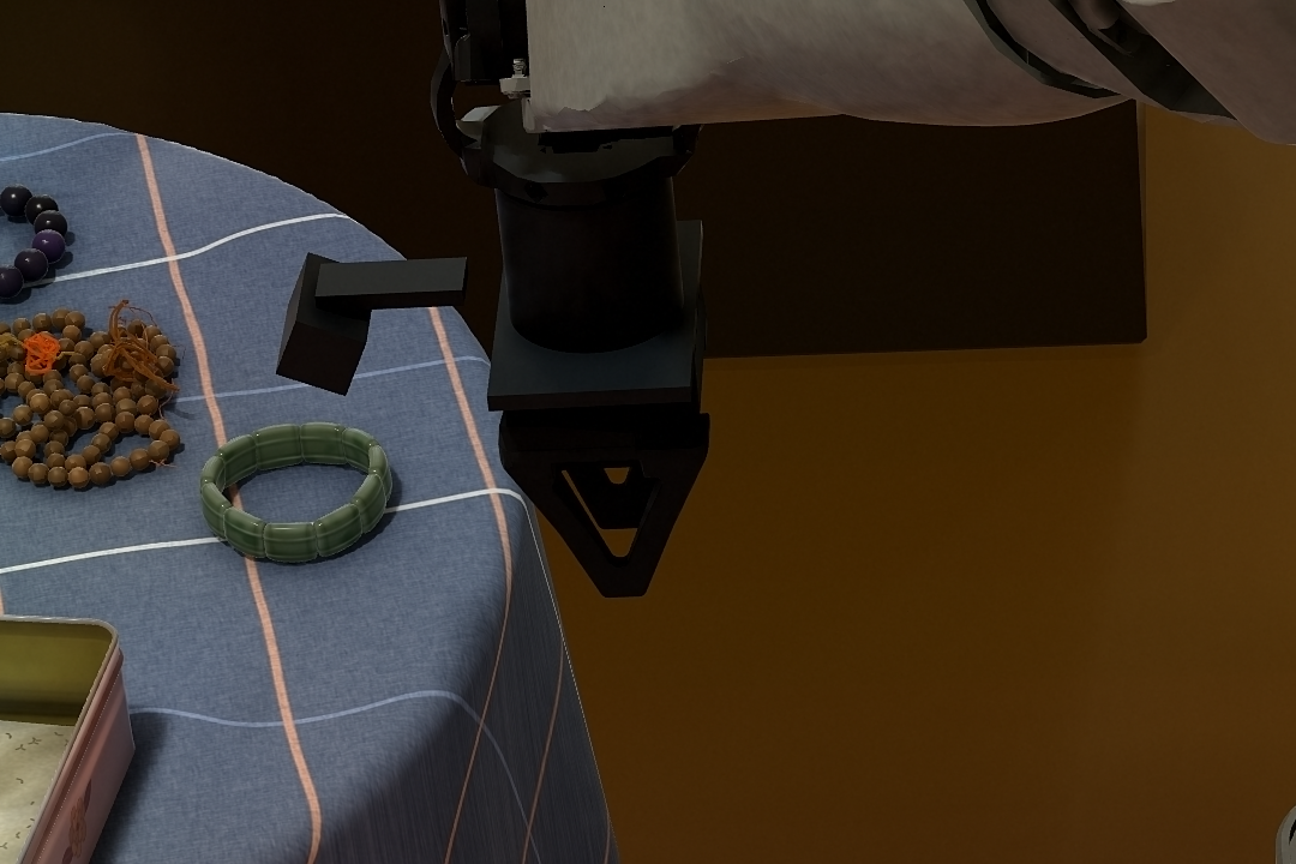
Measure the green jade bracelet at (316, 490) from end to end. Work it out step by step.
Real size ≈ 6.9 cm
Endpoints: (200, 497), (392, 487)
Size in the image = sqrt((392 - 200)^2 + (497 - 487)^2) = 192 px
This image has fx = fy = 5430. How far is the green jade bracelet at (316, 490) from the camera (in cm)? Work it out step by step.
Depth = focal length * real size / size in the image = 5430 * 6.9 / 192 = 195.1 cm
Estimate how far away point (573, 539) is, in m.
1.788
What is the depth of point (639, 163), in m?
1.714
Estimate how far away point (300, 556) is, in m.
1.947
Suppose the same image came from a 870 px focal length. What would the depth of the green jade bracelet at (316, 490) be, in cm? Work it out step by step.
Depth = focal length * real size / size in the image = 870 * 6.9 / 192 = 31.3 cm
